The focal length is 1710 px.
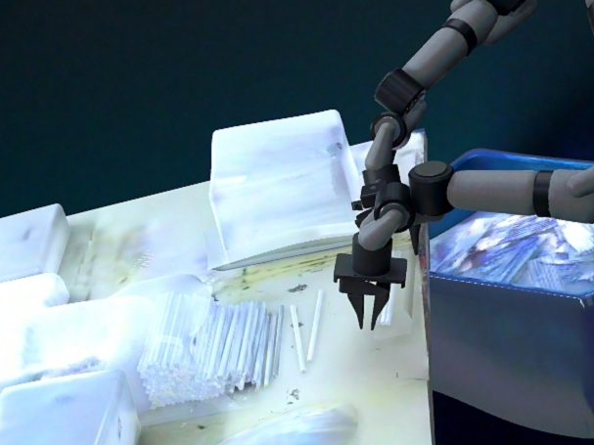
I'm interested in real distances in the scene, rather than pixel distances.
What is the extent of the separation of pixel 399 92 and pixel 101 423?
724 mm

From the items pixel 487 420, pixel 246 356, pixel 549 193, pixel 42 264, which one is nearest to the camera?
pixel 549 193

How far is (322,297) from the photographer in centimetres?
265.2

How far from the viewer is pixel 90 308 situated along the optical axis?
8.735 ft

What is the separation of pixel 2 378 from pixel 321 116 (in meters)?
0.765

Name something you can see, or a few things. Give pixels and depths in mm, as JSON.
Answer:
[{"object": "white rectangular block", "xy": [304, 203], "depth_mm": 2769}]

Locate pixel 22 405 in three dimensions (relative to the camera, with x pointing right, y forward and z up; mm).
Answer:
(-385, 2389, -256)

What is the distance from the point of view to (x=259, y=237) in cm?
281.6

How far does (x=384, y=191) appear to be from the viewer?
2.384 metres

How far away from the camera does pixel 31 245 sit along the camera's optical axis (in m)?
3.021

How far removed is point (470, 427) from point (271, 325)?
0.997 meters

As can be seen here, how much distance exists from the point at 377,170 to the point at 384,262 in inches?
11.39

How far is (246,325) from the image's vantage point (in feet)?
8.488

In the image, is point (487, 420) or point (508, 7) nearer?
point (508, 7)

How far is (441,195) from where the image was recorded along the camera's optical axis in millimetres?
2343

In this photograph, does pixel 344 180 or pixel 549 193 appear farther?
pixel 344 180

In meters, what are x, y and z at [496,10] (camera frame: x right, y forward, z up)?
(0.325, 2.789, 0.345)

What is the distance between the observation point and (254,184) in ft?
9.050
